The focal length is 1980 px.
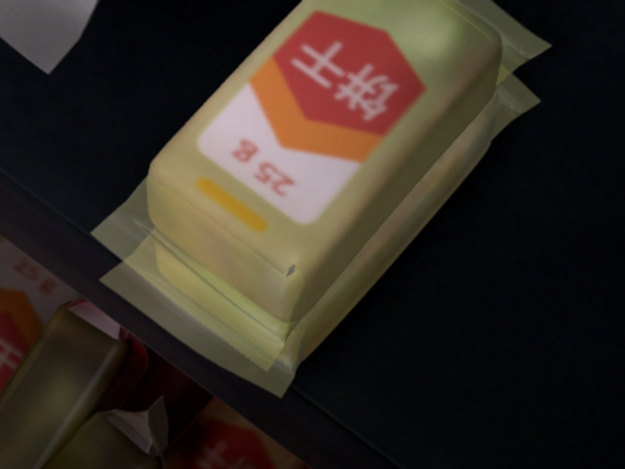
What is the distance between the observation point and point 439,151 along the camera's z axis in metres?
0.37

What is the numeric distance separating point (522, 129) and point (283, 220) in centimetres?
8.5

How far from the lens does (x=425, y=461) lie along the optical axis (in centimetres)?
37.6

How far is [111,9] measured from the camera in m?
0.42

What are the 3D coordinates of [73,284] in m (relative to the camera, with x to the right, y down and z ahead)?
(-0.050, 0.010, 0.412)

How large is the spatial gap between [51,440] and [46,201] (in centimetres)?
12.8

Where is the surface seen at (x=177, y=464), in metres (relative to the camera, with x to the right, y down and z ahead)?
(-0.036, 0.062, 0.533)

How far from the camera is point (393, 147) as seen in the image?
0.35 metres

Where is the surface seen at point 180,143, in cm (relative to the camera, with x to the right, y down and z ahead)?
(-2.4, -1.6, 35.1)

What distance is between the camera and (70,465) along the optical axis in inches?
19.73

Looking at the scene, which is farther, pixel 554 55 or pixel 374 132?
pixel 554 55

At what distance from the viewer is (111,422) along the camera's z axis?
1.660 ft

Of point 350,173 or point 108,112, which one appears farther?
point 108,112

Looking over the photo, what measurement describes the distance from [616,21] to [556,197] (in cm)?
4.6

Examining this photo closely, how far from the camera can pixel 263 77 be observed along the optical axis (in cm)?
35.9

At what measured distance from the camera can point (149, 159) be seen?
40.4cm

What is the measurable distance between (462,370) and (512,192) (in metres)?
0.04

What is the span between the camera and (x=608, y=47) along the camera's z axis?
1.384 feet

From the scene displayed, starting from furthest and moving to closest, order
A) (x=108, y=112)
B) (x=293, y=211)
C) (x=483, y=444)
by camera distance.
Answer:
(x=108, y=112) → (x=483, y=444) → (x=293, y=211)

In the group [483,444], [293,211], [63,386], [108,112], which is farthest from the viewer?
[63,386]

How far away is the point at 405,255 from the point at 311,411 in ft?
0.12

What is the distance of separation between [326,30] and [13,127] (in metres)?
0.08
